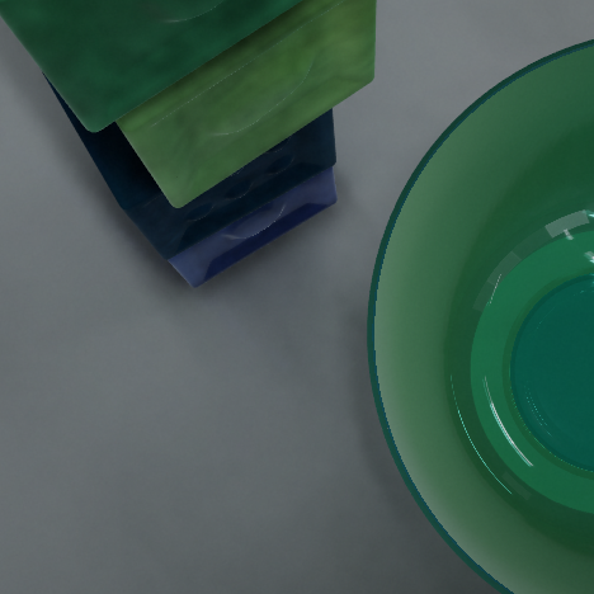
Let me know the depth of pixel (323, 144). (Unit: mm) 279 millimeters.
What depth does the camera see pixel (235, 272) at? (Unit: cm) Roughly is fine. 35 centimeters.
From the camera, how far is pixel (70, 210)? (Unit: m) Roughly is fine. 0.36 meters.
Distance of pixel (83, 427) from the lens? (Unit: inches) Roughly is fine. 14 inches.
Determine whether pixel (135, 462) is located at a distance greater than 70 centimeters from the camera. No.
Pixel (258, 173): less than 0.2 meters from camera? No.
